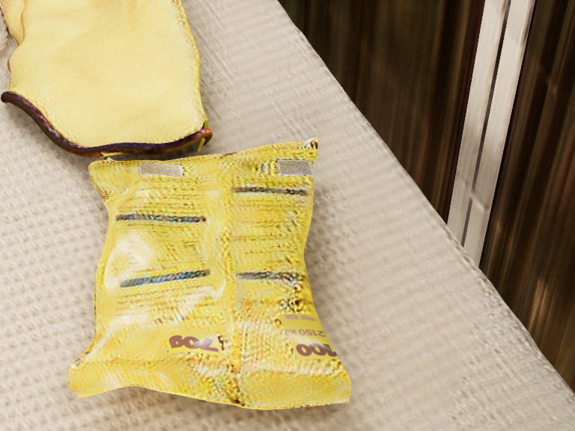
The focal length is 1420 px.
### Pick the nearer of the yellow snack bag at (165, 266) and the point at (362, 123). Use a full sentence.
For the yellow snack bag at (165, 266) versus the point at (362, 123), closer to the camera is the yellow snack bag at (165, 266).

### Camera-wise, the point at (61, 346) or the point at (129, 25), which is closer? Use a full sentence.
Of the point at (61, 346) and the point at (129, 25), the one in front from the camera's view is the point at (61, 346).

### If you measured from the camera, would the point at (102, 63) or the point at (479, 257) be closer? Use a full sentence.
Of the point at (102, 63) and the point at (479, 257), the lower depth value goes to the point at (102, 63).

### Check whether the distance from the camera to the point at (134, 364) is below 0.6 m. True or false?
False.

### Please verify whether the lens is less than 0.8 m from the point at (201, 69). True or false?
False.

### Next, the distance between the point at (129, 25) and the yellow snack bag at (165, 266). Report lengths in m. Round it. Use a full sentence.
The estimated distance from the yellow snack bag at (165, 266) to the point at (129, 25) is 0.25 m.

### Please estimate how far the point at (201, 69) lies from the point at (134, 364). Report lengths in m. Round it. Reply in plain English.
Straight-line distance, the point at (201, 69) to the point at (134, 364): 0.32 m.

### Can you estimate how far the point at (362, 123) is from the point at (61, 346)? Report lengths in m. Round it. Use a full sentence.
The real-world distance between the point at (61, 346) and the point at (362, 123) is approximately 0.31 m.

